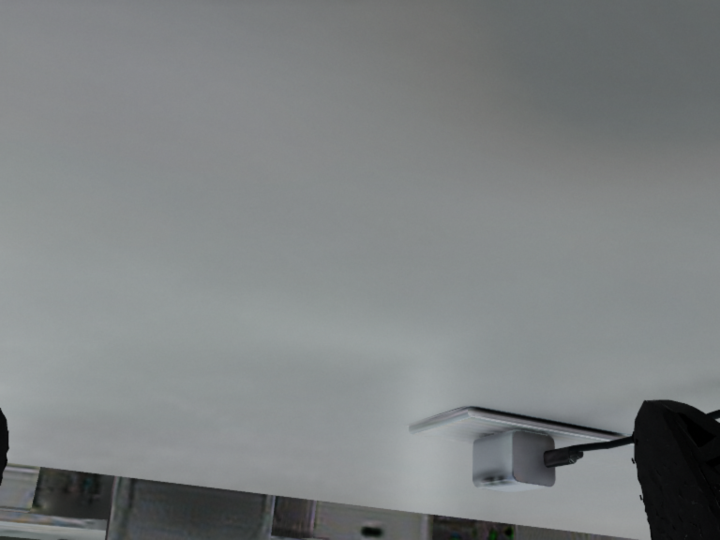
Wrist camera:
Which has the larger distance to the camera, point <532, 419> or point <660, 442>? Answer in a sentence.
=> I think point <532, 419>.
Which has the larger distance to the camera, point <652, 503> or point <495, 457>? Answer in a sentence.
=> I think point <495, 457>.
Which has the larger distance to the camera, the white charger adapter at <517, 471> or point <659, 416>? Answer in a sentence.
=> I think the white charger adapter at <517, 471>.
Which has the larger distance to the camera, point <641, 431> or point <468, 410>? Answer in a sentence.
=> I think point <468, 410>.
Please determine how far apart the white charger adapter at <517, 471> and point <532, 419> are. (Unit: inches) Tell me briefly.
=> roughly 1.3 inches
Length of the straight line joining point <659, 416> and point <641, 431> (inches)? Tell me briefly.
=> About 0.3 inches.
